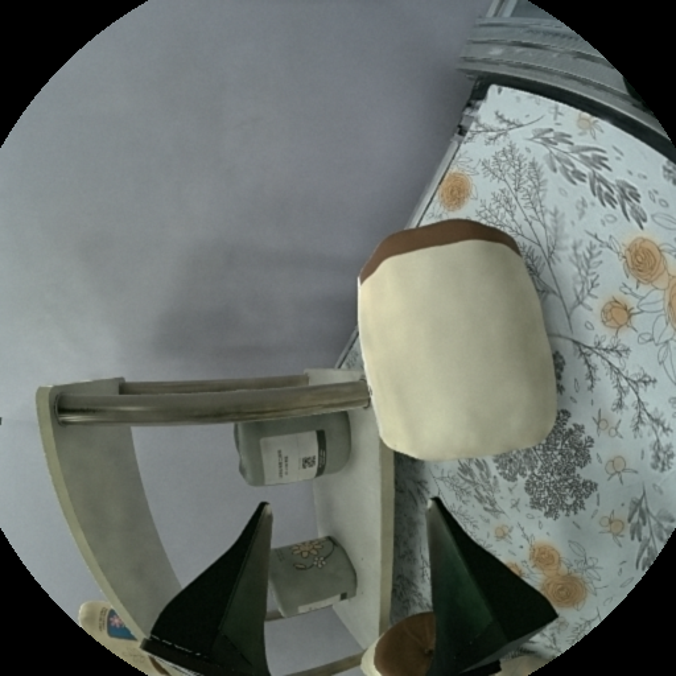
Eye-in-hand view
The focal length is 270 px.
claw alignment to the gray paper towel roll near 297,592: 55 millimetres left, then 237 millimetres down
wrist-cam TCP alignment to the beige paper towel roll near 431,358: 34 millimetres right, then 78 millimetres up
the beige paper towel roll near 431,358 forward distance from tips along the gripper's pointing direction: 16 millimetres
end effector line-up move for the spot at 506,126: 135 millimetres right, then 256 millimetres up
move to the spot at 469,197 in tool frame: 110 millimetres right, then 196 millimetres up, then 121 millimetres forward
the spot at 507,111 side-to-side offset from the jaws: 137 millimetres right
the gray paper towel roll near 297,592 forward offset from the gripper tips along the gripper's pointing direction: 76 millimetres
